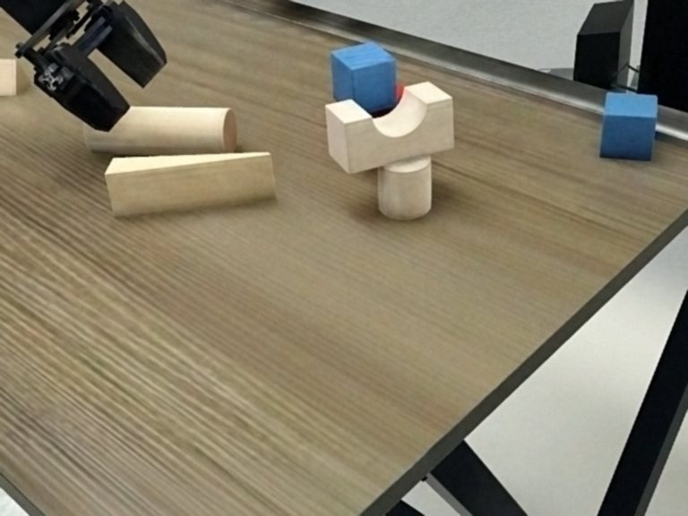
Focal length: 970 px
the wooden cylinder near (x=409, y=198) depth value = 20.2 inches.
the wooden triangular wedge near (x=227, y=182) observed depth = 21.2 inches.
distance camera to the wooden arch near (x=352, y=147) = 19.6 inches.
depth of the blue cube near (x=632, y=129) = 21.7 inches.
